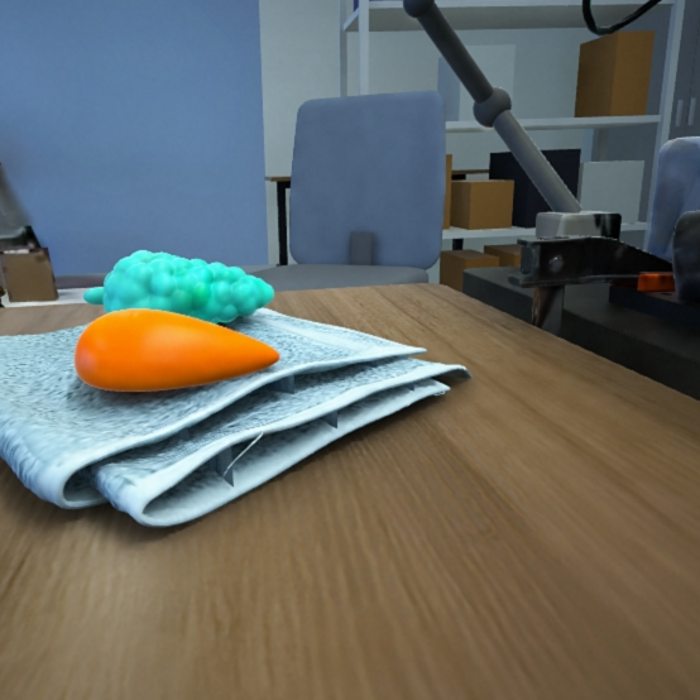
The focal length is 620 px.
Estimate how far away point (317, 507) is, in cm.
17.5
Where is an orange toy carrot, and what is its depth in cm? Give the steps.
Location: (209, 348)
Opposite edges: (75, 350), (274, 350)
Span in the image = 274 - 75 = 199 px
Physical span ~ 7.0 cm
Depth = focal length * physical span / span in the image = 620 * 7.0 / 199 = 21.8 cm
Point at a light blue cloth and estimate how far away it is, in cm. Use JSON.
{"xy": [181, 441], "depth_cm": 19.5}
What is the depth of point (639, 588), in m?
0.137
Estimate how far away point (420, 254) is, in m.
1.862
